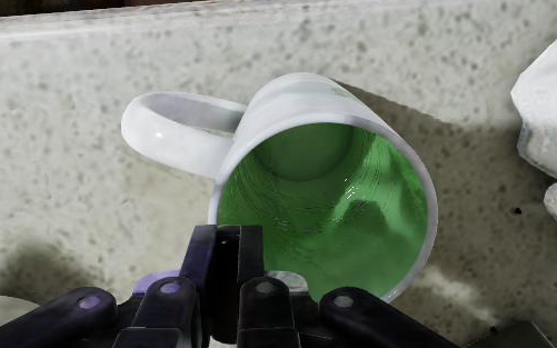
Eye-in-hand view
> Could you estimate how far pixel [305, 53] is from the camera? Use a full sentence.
Pixel [305, 53] appears at a camera distance of 326mm.
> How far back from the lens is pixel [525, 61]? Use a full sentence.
From the lens, pixel [525, 61] is about 331mm away.
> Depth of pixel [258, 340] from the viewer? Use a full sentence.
The depth of pixel [258, 340] is 105mm.
